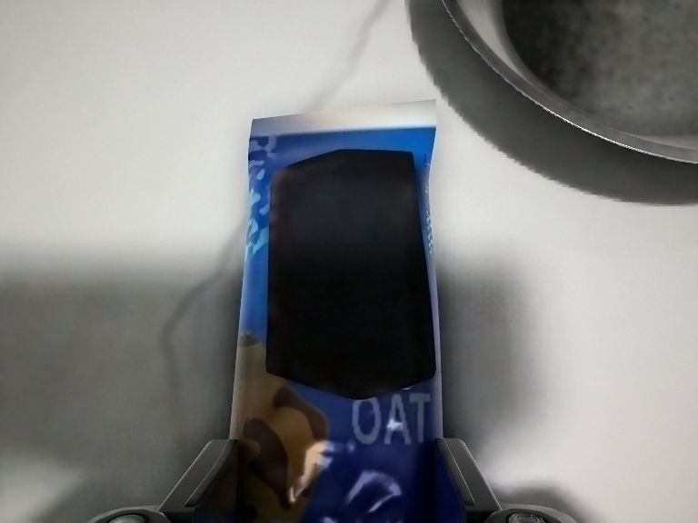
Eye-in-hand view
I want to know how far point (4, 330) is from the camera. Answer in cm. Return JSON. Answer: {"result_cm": 14.7}
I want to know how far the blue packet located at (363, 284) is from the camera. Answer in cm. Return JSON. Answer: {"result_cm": 13.4}
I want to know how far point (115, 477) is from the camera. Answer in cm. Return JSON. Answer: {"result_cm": 13.5}
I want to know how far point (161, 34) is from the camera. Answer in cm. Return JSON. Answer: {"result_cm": 17.7}
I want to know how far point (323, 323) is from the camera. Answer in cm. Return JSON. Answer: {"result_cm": 13.2}
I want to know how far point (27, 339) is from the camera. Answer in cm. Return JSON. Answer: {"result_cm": 14.6}
